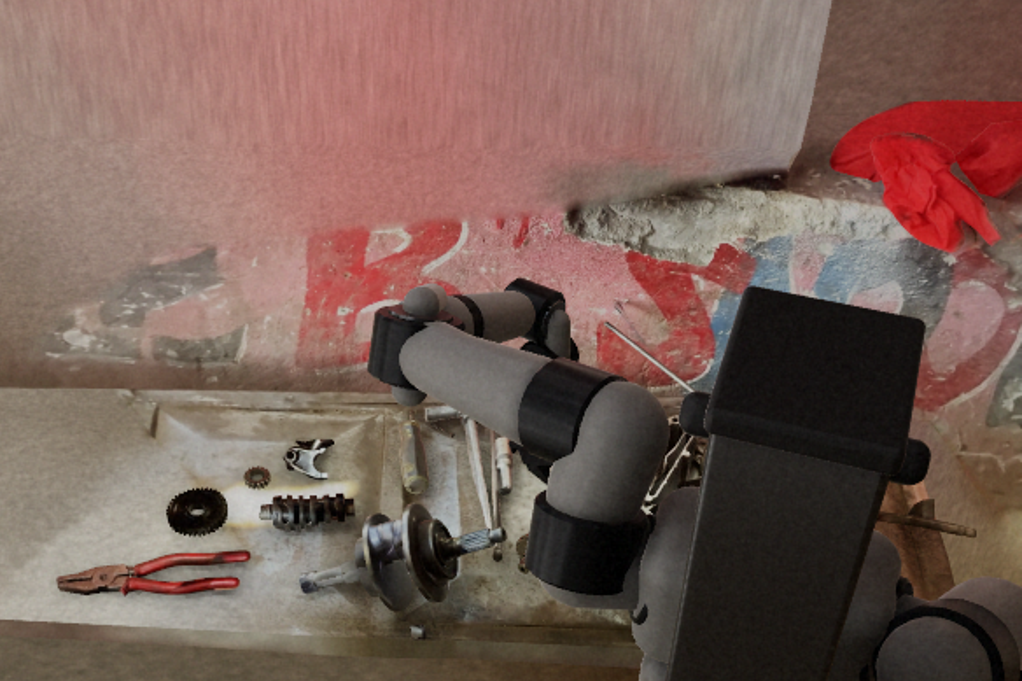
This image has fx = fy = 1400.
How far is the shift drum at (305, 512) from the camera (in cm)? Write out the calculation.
Actual size ≈ 11.5 cm
Endpoints: (261, 512), (355, 512)
Size in pixels = 355 − 261 = 94 px
Distance = focal length × actual size ÷ size in pixels = 1400 × 11.5 ÷ 94 = 171.3 cm
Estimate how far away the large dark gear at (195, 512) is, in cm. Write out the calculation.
Actual size ≈ 7.6 cm
Endpoints: (166, 512), (227, 512)
Size in pixels = 227 − 166 = 61 px
Distance = focal length × actual size ÷ size in pixels = 1400 × 7.6 ÷ 61 = 174.4 cm
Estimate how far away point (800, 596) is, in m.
0.869
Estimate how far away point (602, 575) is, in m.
1.146
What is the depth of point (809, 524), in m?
0.827
